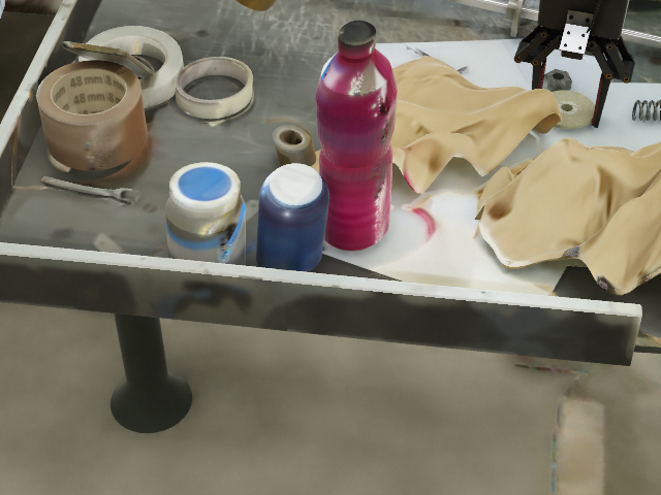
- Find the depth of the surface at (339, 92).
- 4 feet
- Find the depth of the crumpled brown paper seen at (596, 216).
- 4 feet
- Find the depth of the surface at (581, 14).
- 5 feet
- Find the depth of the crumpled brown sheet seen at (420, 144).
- 5 feet
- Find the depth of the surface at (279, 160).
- 5 feet
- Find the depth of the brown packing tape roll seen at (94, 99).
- 5 feet
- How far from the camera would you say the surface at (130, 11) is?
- 6 feet
